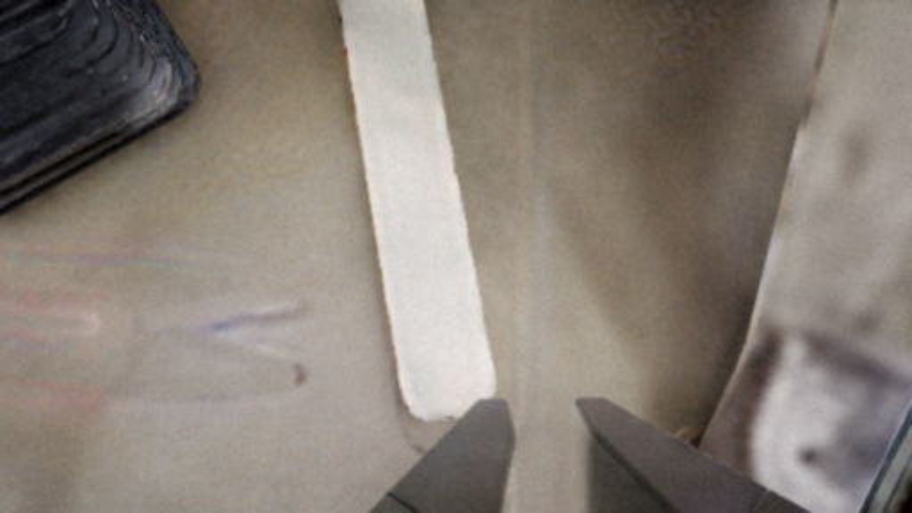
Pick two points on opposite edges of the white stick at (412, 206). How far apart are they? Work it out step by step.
True size ≈ 1.8 cm
Edges: (372, 213), (461, 198)
Size in the image = √((461 − 372)² + (213 − 198)²) = 90 px
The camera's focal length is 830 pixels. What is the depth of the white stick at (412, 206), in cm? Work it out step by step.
Depth = focal length × true size ÷ size in the image = 830 × 1.8 ÷ 90 = 16.6 cm
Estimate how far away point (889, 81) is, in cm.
9.9
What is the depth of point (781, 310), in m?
0.122
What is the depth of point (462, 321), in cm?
15.8
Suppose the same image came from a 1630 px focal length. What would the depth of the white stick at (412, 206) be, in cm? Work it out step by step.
Depth = focal length × true size ÷ size in the image = 1630 × 1.8 ÷ 90 = 32.6 cm
